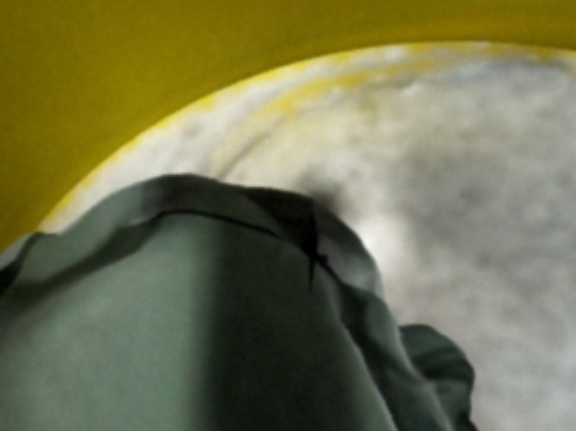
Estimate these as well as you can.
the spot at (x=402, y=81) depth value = 14.1cm
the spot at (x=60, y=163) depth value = 12.8cm
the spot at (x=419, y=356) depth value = 10.3cm
